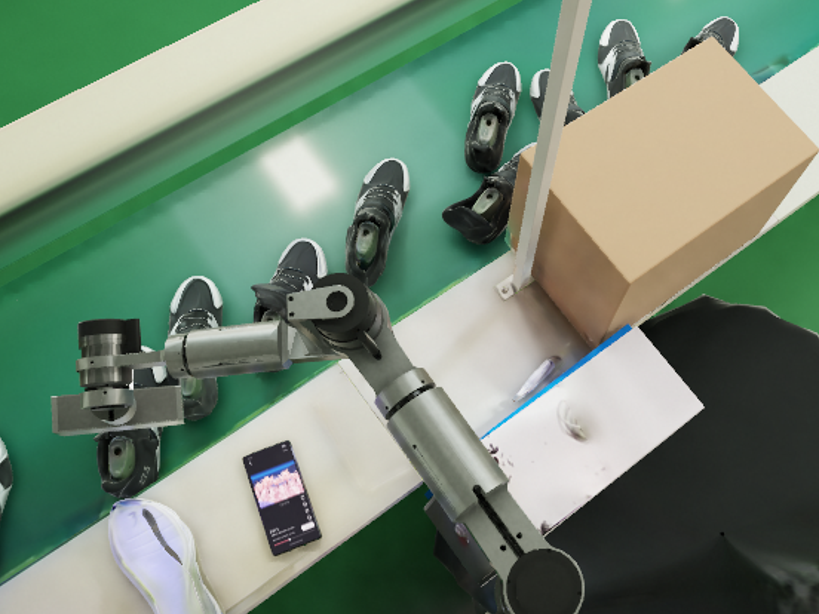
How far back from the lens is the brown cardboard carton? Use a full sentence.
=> The camera's distance to the brown cardboard carton comes out to 4.1 feet.
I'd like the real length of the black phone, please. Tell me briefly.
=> Physically, the black phone is about 0.5 feet in length.
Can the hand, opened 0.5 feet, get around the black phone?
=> yes
